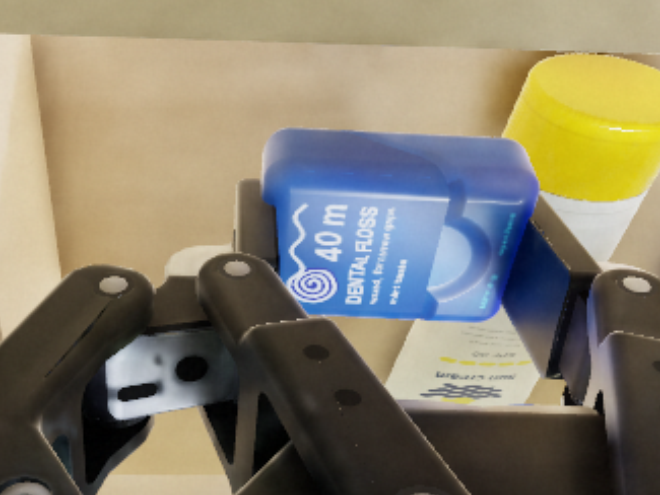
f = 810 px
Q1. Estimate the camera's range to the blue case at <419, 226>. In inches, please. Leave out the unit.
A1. 6.1

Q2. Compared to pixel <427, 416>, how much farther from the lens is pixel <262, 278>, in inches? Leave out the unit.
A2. 0.8

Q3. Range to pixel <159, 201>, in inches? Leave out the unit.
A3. 9.7

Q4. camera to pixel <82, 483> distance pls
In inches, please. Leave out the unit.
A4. 4.2

